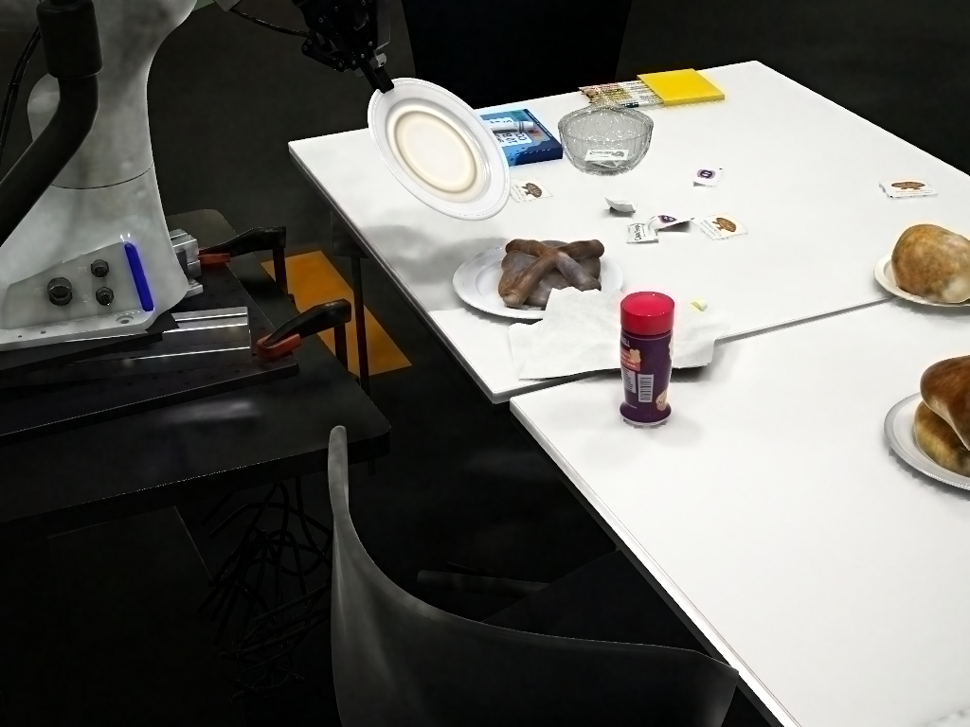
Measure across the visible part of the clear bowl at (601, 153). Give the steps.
Real span ~ 10.7 cm
Edges: (563, 153), (645, 152)
Span in the image = sqrt((645 - 563)**2 + (153 - 152)**2) = 82 px
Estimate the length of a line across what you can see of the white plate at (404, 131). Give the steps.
Real span ~ 18.2 cm
Edges: (383, 93), (501, 211)
Span in the image = sqrt((501 - 383)**2 + (211 - 93)**2) = 167 px
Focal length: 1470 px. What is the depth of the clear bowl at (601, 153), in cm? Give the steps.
Distance from the camera = focal length * real span / span in the image = 1470 * 10.7 / 82 = 191.8 cm
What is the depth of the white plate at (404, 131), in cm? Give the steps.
Distance from the camera = focal length * real span / span in the image = 1470 * 18.2 / 167 = 160.2 cm
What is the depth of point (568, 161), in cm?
196.4
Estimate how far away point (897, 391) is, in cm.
142.5
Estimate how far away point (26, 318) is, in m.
1.434
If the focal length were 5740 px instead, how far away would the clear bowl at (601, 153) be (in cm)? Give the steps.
Distance from the camera = focal length * real span / span in the image = 5740 * 10.7 / 82 = 749.0 cm
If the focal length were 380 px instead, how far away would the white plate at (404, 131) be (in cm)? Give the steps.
Distance from the camera = focal length * real span / span in the image = 380 * 18.2 / 167 = 41.4 cm
